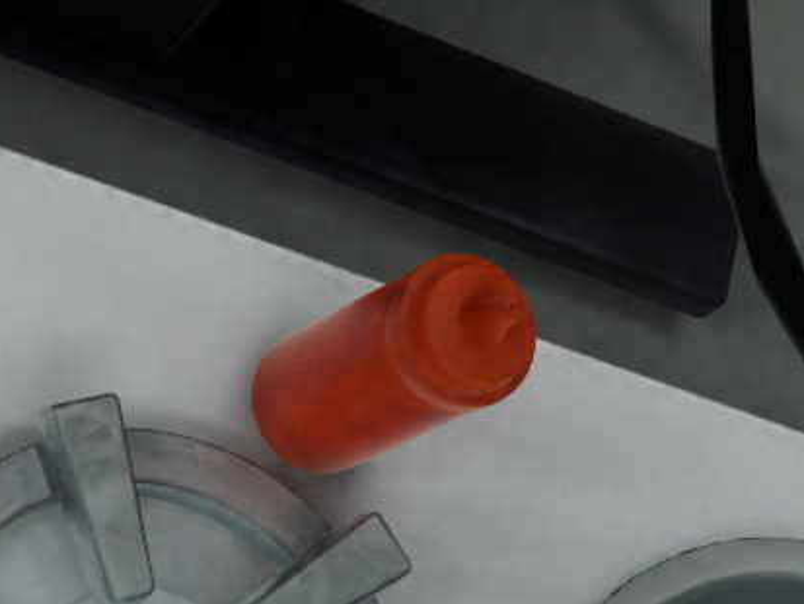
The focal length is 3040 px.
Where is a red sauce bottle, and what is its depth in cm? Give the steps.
Position in the image: (400, 384)
Endpoints: (359, 298), (427, 434)
Size in pixels = sqrt((427 - 359)^2 + (434 - 298)^2) = 152 px
Real size: about 3.5 cm
Depth = focal length * real size / size in pixels = 3040 * 3.5 / 152 = 70.0 cm
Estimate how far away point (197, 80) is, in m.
1.215
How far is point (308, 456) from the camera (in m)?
0.737
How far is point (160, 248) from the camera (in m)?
0.745
